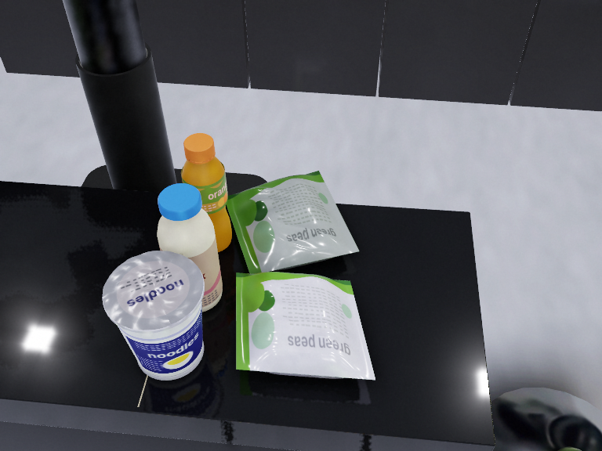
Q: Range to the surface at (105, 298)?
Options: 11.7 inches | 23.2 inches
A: 23.2 inches
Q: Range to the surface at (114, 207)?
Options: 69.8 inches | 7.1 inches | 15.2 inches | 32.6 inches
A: 32.6 inches
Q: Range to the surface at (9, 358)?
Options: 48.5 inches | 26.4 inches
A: 26.4 inches
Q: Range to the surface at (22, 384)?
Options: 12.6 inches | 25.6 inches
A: 25.6 inches
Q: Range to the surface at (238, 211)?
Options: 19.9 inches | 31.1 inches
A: 31.1 inches
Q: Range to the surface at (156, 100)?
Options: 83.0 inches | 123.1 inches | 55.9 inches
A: 55.9 inches
